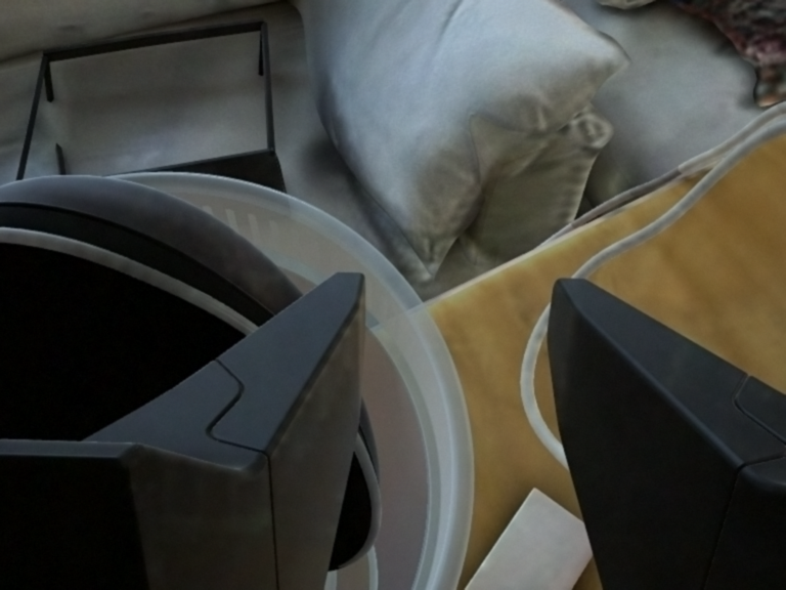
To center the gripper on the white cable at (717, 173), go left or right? right
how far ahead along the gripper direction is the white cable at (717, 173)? 0.126 m
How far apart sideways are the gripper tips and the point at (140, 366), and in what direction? left 0.072 m
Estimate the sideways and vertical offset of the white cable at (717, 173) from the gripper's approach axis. right 0.084 m and down 0.024 m
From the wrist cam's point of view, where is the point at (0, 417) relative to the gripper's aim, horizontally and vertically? left 0.092 m and down 0.047 m
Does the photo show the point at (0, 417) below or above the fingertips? below
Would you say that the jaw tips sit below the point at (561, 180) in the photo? yes
